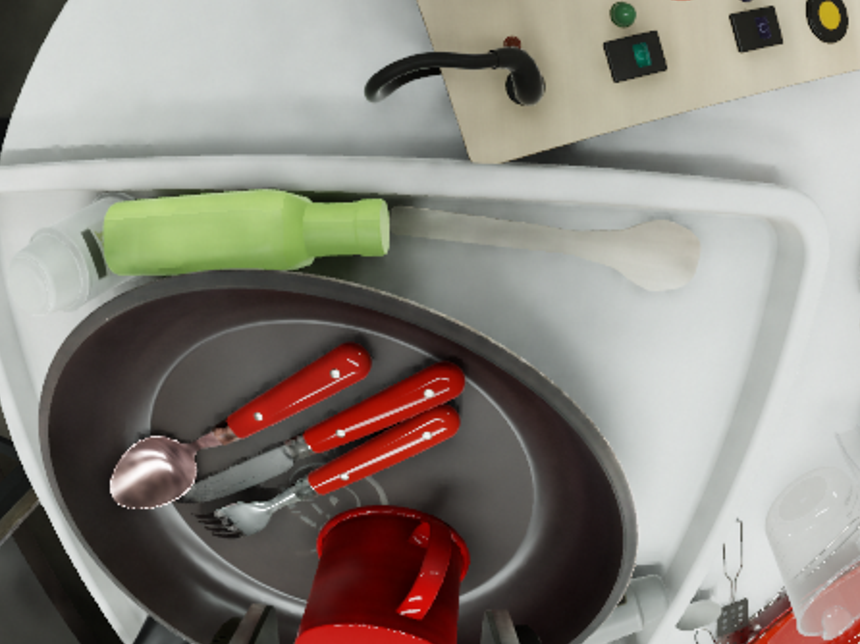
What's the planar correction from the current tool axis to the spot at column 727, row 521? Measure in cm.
To center the spot at column 727, row 521 on the tool axis, the gripper moves 18.3 cm to the right and 2.3 cm down.

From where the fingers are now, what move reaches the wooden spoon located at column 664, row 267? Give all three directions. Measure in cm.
12.0 cm to the right, 11.5 cm up and 6.8 cm forward in the gripper frame.

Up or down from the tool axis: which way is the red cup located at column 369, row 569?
In the gripper's frame, the vertical direction toward the red cup located at column 369, row 569 is down.

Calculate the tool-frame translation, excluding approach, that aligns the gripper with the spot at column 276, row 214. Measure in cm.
Aligning the claw with the spot at column 276, row 214 in the gripper frame takes 3.8 cm to the left and 13.2 cm up.

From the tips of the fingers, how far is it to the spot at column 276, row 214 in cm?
14.3 cm in a straight line.

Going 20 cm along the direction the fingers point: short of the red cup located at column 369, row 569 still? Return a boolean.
False

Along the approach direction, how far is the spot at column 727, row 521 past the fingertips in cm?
About 9.6 cm.

